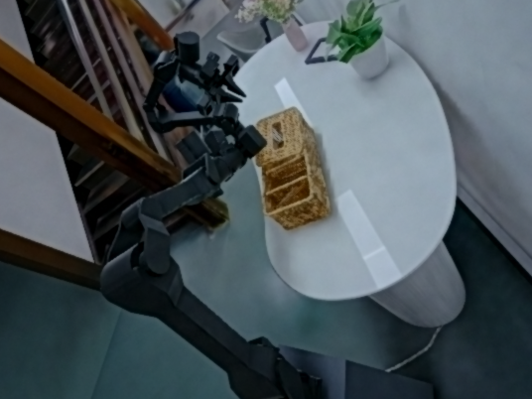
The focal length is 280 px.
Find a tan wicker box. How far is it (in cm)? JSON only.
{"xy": [313, 203], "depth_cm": 60.4}
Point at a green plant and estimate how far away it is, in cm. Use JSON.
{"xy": [372, 50], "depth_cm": 71.1}
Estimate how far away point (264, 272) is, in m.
1.602
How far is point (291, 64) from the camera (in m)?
1.110
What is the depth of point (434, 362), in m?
0.961
